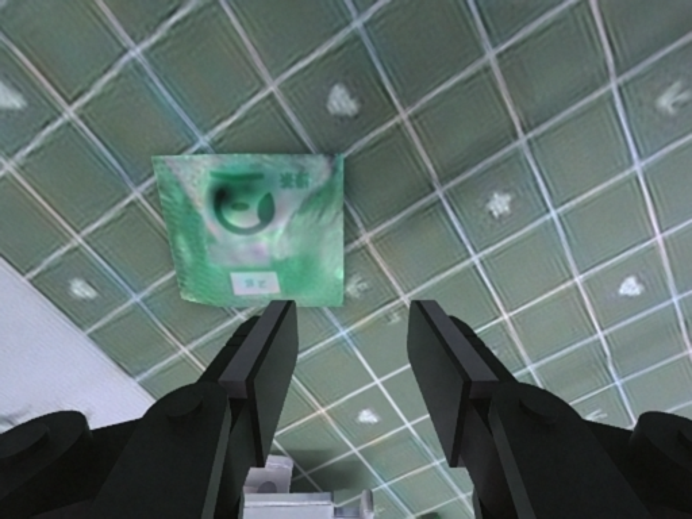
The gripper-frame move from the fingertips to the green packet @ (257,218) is 2.0 inches to the left, 1.0 inches up and 2.9 inches forward.
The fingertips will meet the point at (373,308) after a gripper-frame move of 0.6 inches to the right, 1.3 inches down and 3.2 inches forward.
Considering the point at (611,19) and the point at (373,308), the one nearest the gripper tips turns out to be the point at (373,308).
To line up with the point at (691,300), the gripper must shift right.
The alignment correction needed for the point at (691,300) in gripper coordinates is 8.7 inches to the right and 1.1 inches down.
